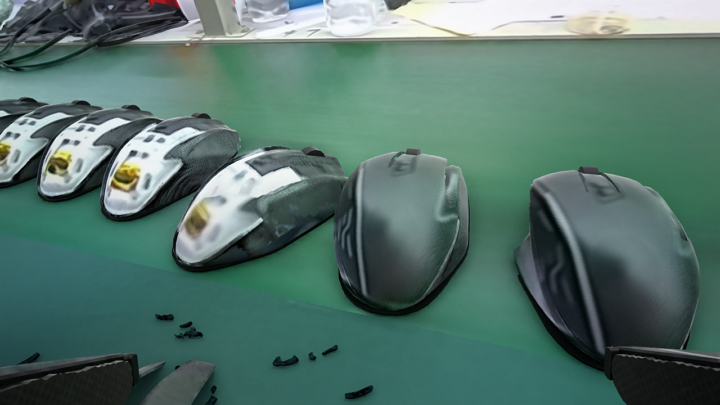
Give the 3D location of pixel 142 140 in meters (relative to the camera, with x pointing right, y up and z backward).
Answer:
(-0.159, 0.045, -0.331)

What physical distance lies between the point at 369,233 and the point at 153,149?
0.615ft

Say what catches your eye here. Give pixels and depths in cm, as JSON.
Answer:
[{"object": "opened computer mouse", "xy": [258, 189], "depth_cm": 26.3}, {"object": "dark computer mouse", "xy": [597, 230], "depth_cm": 19.4}]

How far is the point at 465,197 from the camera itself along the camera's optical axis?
0.26 m

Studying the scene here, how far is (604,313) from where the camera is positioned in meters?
0.18

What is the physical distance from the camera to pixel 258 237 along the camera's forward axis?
0.842ft

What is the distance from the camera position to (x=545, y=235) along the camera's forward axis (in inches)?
8.05

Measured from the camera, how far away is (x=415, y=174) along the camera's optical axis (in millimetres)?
242

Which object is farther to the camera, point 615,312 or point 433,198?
point 433,198

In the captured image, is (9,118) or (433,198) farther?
(9,118)

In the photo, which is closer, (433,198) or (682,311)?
(682,311)

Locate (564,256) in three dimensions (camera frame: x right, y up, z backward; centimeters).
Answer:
(8.8, -2.3, -19.4)

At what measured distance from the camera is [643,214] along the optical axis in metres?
0.20

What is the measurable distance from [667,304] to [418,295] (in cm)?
9.9

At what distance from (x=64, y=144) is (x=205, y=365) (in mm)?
247

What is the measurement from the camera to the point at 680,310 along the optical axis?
0.18 m

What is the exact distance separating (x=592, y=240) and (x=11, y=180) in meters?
0.43

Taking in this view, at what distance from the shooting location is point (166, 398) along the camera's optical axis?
0.18m
